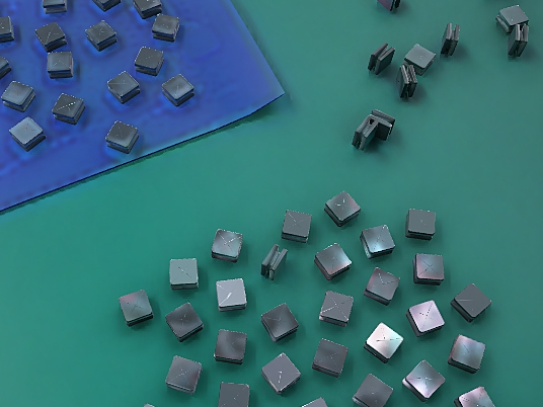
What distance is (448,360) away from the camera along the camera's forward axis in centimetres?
14.1

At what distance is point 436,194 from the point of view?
0.16m

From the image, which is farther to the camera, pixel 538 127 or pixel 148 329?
pixel 538 127

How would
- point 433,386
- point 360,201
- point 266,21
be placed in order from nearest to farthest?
1. point 433,386
2. point 360,201
3. point 266,21

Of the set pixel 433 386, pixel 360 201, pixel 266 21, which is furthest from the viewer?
pixel 266 21

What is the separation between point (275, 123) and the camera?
16.8cm

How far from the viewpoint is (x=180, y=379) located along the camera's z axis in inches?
5.27

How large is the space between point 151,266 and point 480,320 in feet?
0.23

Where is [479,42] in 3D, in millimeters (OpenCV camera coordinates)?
(53, -41, 184)

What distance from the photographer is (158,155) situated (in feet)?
0.53

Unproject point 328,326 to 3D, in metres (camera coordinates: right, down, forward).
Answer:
(0.012, 0.025, 0.144)

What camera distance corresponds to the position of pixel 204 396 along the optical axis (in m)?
0.14

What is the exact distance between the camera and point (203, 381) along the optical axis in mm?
137

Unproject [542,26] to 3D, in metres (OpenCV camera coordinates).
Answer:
(0.070, -0.046, 0.187)

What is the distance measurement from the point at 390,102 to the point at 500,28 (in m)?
0.04

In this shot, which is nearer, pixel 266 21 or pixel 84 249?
pixel 84 249

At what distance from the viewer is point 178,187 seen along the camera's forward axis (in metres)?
0.16

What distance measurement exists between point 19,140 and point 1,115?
1.1cm

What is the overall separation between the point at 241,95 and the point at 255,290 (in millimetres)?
49

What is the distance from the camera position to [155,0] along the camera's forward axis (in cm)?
18.0

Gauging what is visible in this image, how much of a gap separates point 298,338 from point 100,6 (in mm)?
100

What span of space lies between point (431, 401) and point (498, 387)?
1.4cm

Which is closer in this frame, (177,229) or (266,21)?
(177,229)
